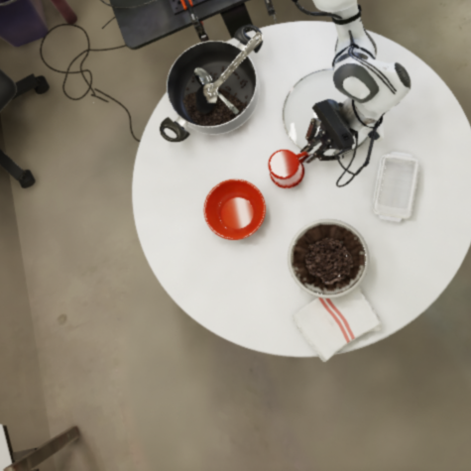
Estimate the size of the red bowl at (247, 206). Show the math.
Real span ≈ 16.4 cm
Edges: (203, 209), (265, 209)
Apparent span = 265 - 203 = 62 px
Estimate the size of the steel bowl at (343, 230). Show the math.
Real span ≈ 20.0 cm
Edges: (287, 258), (369, 258)
Apparent span = 369 - 287 = 82 px
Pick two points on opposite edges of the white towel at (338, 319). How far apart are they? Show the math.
Real span ≈ 18.2 cm
Edges: (305, 338), (368, 302)
Apparent span = √((368 - 305)² + (338 - 302)²) = 73 px
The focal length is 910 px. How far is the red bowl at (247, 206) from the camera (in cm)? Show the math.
Distance = focal length × real span / apparent span = 910 × 16.4 / 62 = 240.7 cm
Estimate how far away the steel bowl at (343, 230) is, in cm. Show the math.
Distance = focal length × real span / apparent span = 910 × 20.0 / 82 = 222.0 cm
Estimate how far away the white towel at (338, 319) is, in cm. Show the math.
Distance = focal length × real span / apparent span = 910 × 18.2 / 73 = 226.9 cm
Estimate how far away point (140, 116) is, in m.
3.366
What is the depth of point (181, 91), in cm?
255.1
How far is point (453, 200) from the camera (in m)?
2.297
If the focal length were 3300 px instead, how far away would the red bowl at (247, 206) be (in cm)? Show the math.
Distance = focal length × real span / apparent span = 3300 × 16.4 / 62 = 872.9 cm
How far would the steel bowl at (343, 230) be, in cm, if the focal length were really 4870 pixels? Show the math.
Distance = focal length × real span / apparent span = 4870 × 20.0 / 82 = 1187.8 cm
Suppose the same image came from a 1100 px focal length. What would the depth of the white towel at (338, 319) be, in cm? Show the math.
Distance = focal length × real span / apparent span = 1100 × 18.2 / 73 = 274.2 cm
